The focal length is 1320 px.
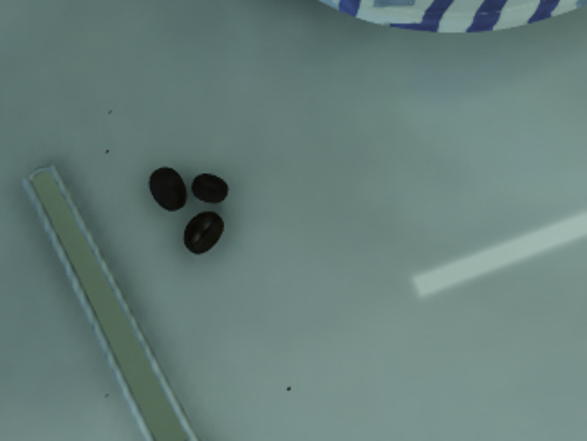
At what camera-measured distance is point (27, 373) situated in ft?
1.122

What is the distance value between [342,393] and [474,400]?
3.4cm

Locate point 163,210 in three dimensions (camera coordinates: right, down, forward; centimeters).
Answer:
(-3.4, -0.3, 34.9)

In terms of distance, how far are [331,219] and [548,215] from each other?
0.057 metres

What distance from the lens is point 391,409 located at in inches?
13.26

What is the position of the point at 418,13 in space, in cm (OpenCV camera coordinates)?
(3.0, -5.0, 31.9)

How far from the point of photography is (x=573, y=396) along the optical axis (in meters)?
0.336

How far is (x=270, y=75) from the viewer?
1.167 feet

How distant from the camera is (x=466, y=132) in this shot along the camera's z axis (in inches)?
13.81

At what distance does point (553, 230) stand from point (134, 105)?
0.116 m

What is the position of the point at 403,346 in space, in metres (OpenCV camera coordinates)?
(0.029, 0.032, 0.340)

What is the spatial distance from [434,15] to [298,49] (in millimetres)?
50

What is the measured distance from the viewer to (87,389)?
341 millimetres

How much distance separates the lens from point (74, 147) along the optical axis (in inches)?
13.92

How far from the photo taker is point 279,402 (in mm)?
338

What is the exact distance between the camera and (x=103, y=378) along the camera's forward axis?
34.1 cm

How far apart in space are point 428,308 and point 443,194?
0.031 m

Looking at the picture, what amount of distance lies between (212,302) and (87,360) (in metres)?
0.036
